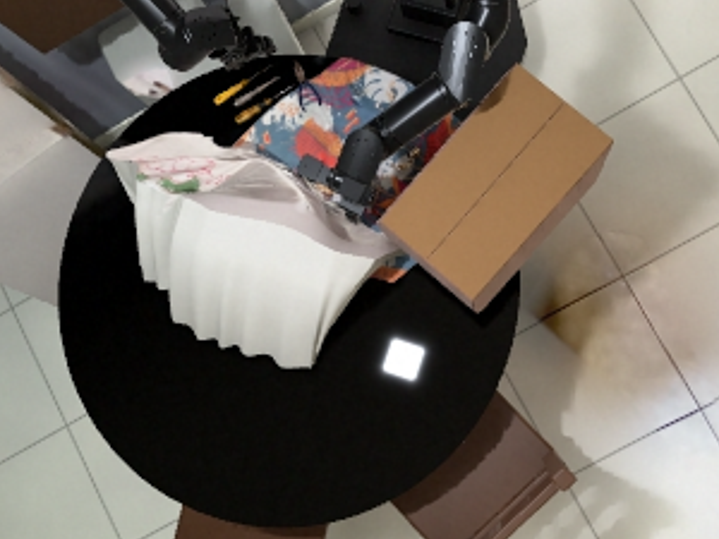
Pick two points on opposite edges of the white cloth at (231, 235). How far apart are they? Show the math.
Actual size ~ 44.9 cm
Opposite edges: (172, 319), (282, 165)
Apparent size = sqrt((282 - 172)**2 + (319 - 165)**2) = 189 px
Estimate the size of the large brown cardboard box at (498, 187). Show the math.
Actual size ~ 40.9 cm
Opposite edges: (426, 270), (570, 105)
Apparent size = sqrt((570 - 426)**2 + (270 - 105)**2) = 219 px
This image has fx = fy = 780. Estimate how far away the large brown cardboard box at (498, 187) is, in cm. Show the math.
Depth = focal length * actual size / apparent size = 780 * 40.9 / 219 = 145.7 cm
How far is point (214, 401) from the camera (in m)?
1.83
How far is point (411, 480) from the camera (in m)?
1.75
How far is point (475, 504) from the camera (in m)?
1.97
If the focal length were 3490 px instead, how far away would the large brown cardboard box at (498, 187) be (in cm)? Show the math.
Depth = focal length * actual size / apparent size = 3490 * 40.9 / 219 = 651.8 cm
